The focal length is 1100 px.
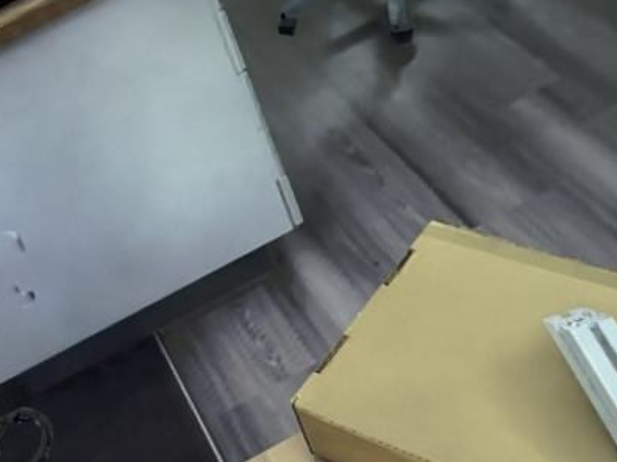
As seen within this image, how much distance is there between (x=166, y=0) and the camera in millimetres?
2004

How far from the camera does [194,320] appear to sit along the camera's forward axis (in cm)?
248.8

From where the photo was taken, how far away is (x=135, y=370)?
2.424m

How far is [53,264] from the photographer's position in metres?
2.216

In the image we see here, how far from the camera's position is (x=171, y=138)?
217.2 cm

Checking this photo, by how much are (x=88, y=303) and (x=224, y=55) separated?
61.0 cm

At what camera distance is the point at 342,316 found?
2.383 meters

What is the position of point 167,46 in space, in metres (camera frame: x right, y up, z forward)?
(-0.264, 0.347, 2.056)

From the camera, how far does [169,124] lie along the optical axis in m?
2.153

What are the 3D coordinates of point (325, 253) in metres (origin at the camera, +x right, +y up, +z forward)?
(0.038, -0.052, 2.537)

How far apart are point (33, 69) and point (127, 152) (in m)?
0.269

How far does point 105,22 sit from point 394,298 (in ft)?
3.656

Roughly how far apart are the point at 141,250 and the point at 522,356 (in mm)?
1432

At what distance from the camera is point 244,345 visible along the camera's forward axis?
2393 mm

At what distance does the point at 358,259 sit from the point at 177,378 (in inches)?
19.20

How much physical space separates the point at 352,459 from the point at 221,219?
1.380 metres

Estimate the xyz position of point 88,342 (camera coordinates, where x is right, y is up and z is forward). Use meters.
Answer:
(-0.483, -0.245, 2.379)

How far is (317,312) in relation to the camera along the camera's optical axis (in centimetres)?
240.9
